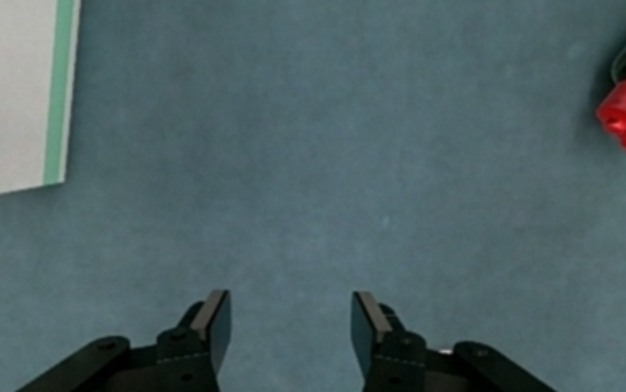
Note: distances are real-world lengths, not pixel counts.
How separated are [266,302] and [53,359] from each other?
0.18m

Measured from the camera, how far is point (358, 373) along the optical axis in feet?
1.01

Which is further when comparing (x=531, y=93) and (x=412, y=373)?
(x=531, y=93)

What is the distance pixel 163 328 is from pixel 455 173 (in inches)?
9.91

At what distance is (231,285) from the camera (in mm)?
289

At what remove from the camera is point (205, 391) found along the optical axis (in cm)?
7.6

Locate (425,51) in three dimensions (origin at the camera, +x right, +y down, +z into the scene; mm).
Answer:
(75, -98, 278)

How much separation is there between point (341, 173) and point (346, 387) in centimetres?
17.5

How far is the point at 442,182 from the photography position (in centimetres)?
29.1

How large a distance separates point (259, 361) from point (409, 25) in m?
0.27

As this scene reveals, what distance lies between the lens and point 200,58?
0.872 feet

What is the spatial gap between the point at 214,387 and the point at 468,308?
27.4cm

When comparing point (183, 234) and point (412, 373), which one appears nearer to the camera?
point (412, 373)

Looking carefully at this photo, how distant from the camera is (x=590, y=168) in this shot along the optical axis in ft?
0.98

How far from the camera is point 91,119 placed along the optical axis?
26.5 cm

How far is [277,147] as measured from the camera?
0.912ft

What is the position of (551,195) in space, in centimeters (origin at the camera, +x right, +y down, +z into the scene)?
(17.4, 0.1, 29.9)

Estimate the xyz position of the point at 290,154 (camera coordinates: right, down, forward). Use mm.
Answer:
(-19, -29, 279)

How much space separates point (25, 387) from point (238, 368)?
23.8 centimetres

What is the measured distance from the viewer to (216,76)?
10.56 inches
